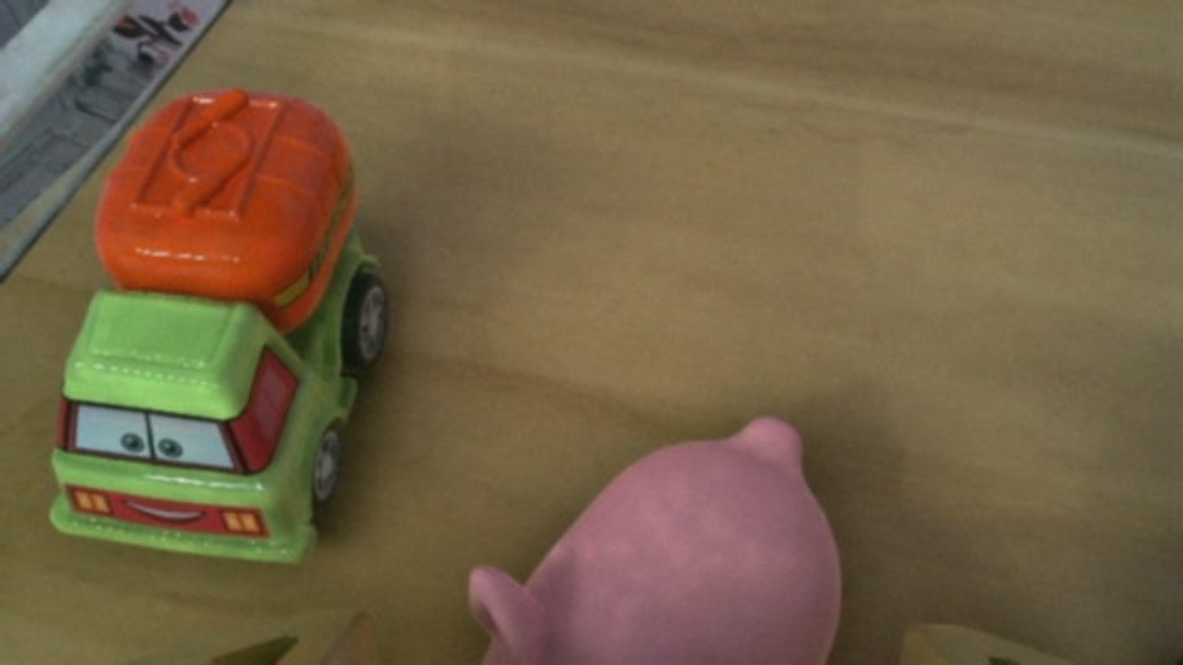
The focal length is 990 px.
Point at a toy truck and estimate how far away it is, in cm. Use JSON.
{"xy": [163, 374], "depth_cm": 10.2}
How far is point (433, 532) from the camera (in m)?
0.122
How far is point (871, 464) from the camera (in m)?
0.128
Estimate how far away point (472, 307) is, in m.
0.144
